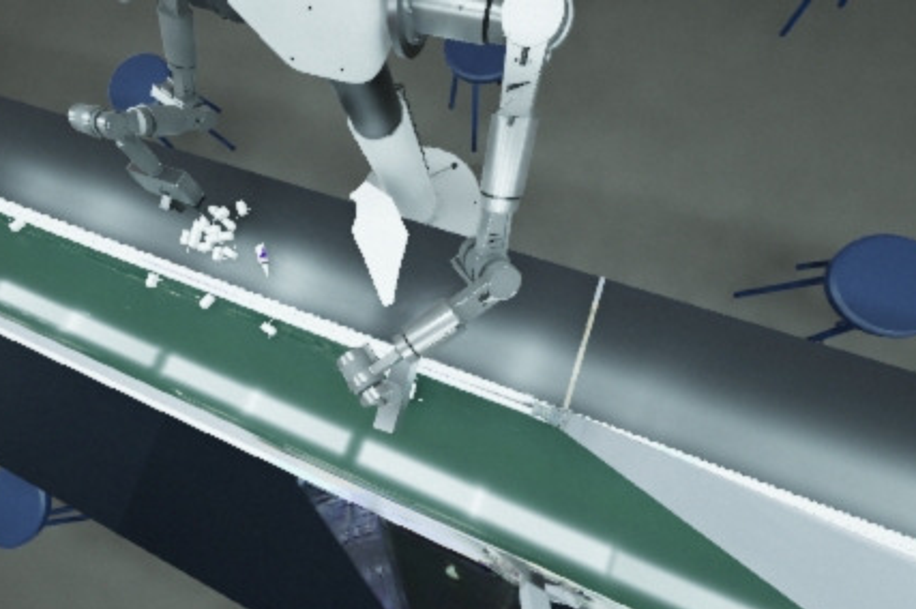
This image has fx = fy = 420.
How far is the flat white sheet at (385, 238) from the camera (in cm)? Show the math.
True size ≈ 13.6 cm
Edge pixels: (360, 249), (405, 231)
Size in pixels = √((405 - 360)² + (249 - 231)²) = 48 px
Distance = focal length · true size / size in pixels = 420 · 13.6 / 48 = 119.0 cm
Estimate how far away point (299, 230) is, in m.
1.245
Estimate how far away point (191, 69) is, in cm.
108.8
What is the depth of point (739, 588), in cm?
91.6
